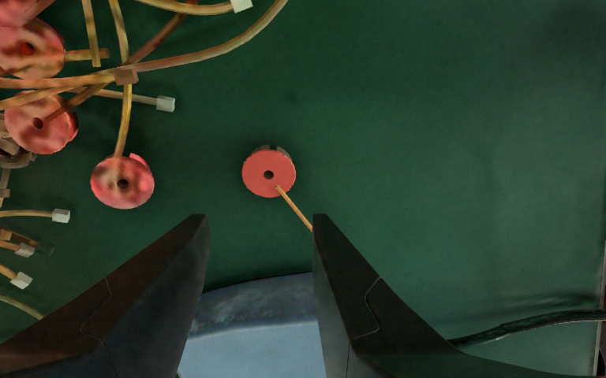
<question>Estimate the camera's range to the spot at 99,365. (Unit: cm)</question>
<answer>6 centimeters</answer>
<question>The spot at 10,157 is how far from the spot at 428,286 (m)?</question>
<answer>0.17 meters</answer>
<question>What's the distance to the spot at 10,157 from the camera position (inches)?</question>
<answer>5 inches</answer>
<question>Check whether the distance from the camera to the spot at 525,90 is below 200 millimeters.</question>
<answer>Yes</answer>
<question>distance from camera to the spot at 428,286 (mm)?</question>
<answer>181 millimeters</answer>
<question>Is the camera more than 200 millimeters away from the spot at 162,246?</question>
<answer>No</answer>
